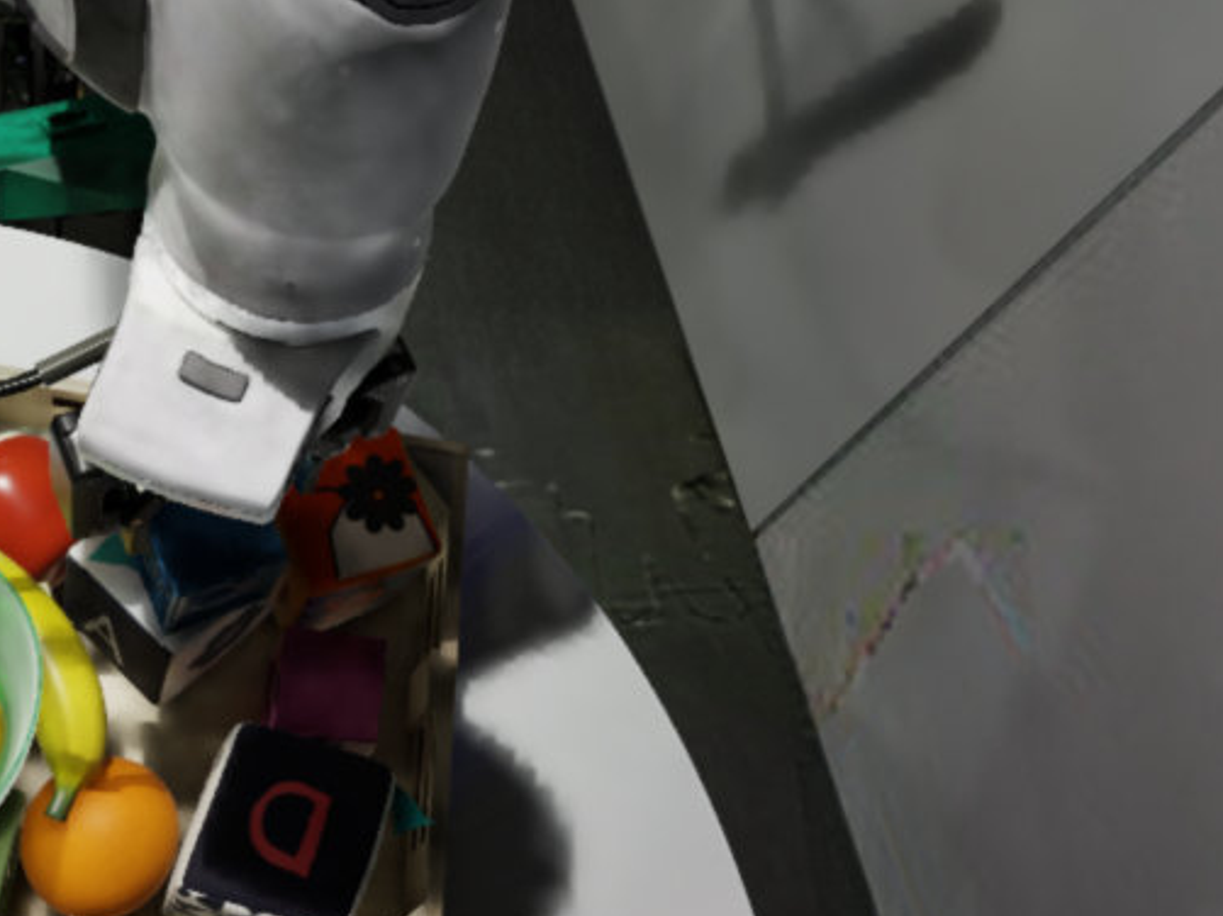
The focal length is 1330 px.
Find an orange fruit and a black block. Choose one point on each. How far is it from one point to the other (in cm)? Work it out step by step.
Orange fruit: at (110, 858), depth ≈ 57.8 cm
Black block: at (298, 849), depth ≈ 58.6 cm
Gap in the image plane ≈ 8.1 cm
Depth gap = 58.6 − 57.8 = 0.8 cm
Straight-line distance = √(gap in the image plane² + depth gap²) = √(8.1² + 0.8²) = 8.1 cm
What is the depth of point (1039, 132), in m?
1.189
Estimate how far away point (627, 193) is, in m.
1.957
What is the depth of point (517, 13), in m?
2.095
